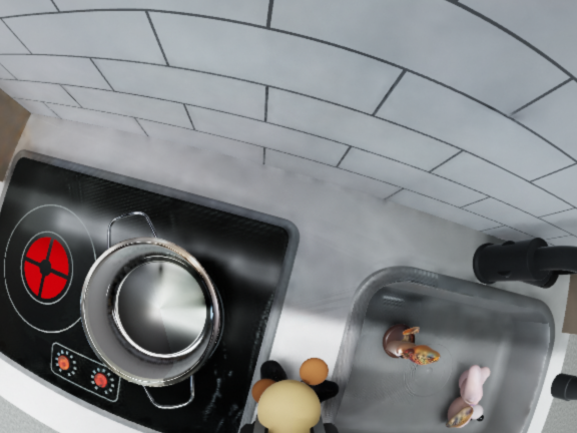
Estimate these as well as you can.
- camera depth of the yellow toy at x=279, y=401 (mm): 125
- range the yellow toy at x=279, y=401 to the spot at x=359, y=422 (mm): 201
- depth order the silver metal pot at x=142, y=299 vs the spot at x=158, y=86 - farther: silver metal pot at x=142, y=299
